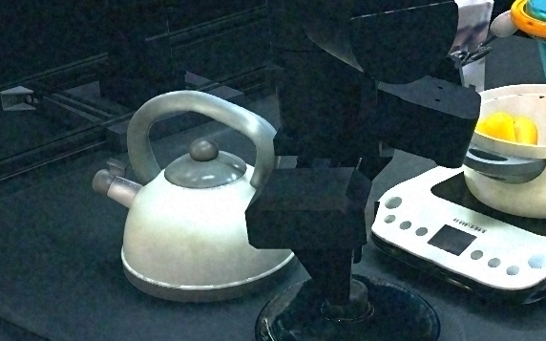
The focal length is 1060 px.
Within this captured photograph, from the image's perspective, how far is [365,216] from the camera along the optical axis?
0.528m

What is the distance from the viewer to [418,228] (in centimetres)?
72.2

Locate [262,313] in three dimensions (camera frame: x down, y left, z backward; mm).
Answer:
(90, 7, -672)

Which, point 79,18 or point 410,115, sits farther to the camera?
point 79,18

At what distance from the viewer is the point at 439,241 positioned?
70.6 centimetres

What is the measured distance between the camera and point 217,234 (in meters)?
0.695

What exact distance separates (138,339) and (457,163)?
234 millimetres

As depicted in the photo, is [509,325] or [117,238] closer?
[509,325]

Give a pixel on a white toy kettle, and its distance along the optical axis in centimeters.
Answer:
(199, 241), 69.5 centimeters

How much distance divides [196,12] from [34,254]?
529 millimetres

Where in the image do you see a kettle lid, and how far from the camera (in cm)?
(209, 164), 71.7 cm

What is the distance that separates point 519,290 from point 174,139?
40.6 cm

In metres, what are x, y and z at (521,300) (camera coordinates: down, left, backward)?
(0.081, -0.155, -0.657)

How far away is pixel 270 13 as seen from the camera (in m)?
0.569

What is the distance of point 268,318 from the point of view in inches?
25.91

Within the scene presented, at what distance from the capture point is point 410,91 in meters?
0.578

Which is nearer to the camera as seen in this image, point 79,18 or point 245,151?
point 245,151

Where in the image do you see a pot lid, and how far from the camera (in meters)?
(312, 331), 0.637 meters

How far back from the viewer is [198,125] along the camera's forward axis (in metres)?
0.993

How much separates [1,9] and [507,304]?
66.5cm
